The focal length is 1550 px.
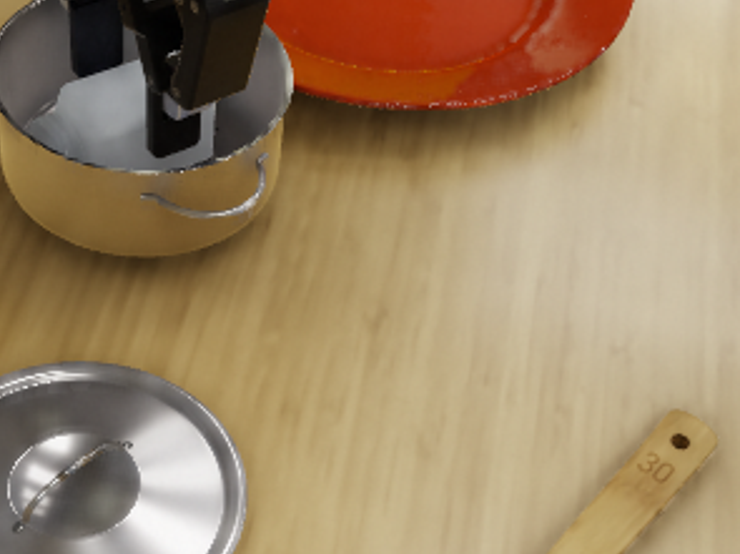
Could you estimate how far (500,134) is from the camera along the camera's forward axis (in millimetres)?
726

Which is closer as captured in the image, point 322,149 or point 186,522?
point 186,522

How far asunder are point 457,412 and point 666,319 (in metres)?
0.11

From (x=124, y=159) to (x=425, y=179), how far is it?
13.4cm

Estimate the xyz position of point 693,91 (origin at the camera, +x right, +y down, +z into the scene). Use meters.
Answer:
(0.161, -0.093, 0.764)

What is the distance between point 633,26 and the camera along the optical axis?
79.4 cm

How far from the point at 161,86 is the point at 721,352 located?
255 mm

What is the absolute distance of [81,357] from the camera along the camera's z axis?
2.002 ft

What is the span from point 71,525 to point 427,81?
275 millimetres

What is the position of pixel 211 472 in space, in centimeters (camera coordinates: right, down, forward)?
(-5.8, 7.2, 57.7)

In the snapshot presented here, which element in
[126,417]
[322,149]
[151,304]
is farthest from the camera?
[322,149]

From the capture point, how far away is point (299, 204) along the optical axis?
680 mm

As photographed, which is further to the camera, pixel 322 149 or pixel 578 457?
pixel 322 149

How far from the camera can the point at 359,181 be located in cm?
69.3

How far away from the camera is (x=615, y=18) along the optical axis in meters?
0.76

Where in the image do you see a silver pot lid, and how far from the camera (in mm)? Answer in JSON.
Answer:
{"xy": [134, 487], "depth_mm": 562}

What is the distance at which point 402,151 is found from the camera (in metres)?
0.71

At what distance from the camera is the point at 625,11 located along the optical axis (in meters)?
0.76
